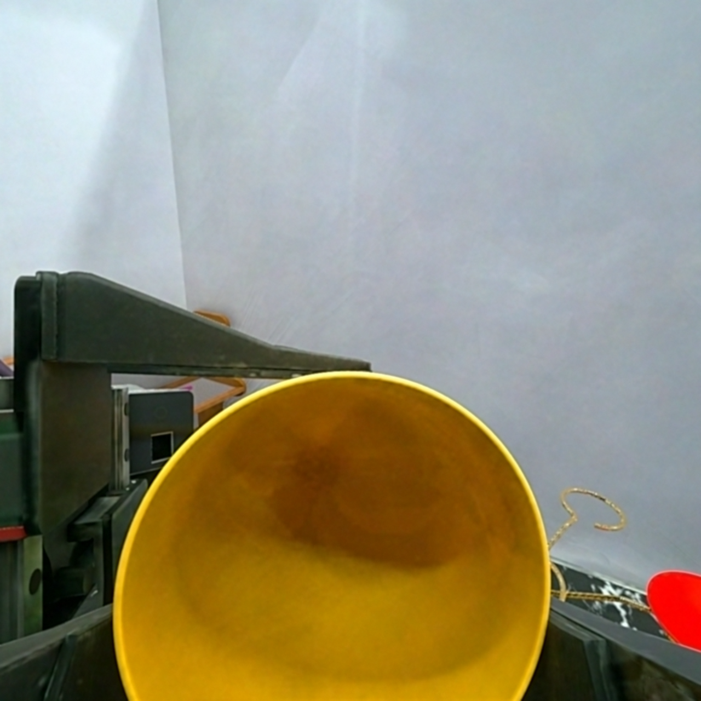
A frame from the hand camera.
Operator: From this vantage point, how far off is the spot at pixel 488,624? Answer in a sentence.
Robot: Its depth is about 9.4 centimeters.
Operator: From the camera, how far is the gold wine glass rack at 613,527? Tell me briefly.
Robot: 32.0 centimeters, roughly.
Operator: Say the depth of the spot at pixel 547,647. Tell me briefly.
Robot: Maybe 8.1 centimeters.
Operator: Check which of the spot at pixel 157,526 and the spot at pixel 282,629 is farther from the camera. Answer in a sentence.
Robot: The spot at pixel 282,629 sits farther back.
